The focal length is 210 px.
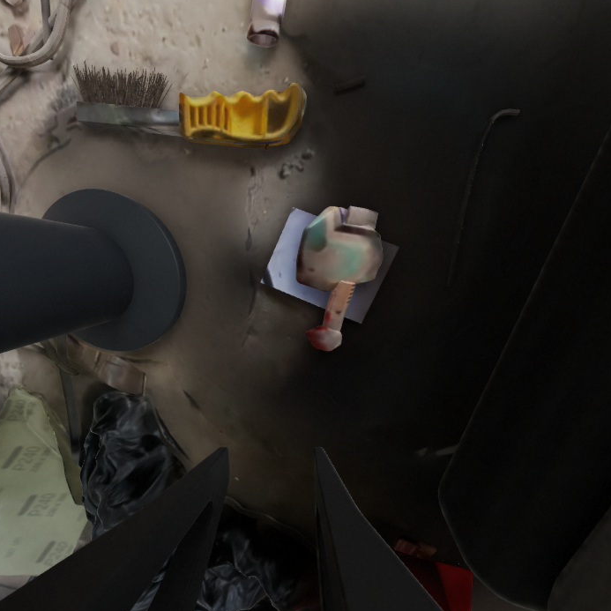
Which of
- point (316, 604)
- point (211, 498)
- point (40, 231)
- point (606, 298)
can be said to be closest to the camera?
point (211, 498)

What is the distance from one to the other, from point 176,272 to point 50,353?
199mm

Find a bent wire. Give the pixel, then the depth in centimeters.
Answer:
[461, 219], 17.8 centimeters

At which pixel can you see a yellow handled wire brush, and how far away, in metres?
(201, 122), 0.169 metres

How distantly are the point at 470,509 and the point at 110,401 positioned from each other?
1.145 feet

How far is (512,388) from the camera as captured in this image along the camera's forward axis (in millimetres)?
131

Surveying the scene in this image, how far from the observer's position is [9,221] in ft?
0.42

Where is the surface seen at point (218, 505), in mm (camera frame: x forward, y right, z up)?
(70, -29, -65)

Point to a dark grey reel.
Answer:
(22, 265)

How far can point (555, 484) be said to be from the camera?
4.27 inches

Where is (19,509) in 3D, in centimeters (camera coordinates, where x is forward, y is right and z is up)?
(26.0, -34.9, -24.8)

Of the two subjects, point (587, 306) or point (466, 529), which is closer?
point (587, 306)

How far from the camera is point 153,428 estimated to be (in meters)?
0.25

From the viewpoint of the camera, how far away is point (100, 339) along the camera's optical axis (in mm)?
219

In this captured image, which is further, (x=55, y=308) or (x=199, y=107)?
(x=199, y=107)

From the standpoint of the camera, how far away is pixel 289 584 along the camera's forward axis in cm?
22.8

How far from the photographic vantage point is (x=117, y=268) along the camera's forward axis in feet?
0.59

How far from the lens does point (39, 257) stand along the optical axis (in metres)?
0.13

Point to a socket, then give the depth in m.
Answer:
(269,9), 0.159 m

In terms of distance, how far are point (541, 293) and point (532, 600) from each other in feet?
0.55

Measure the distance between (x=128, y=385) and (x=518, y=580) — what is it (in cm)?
35.2
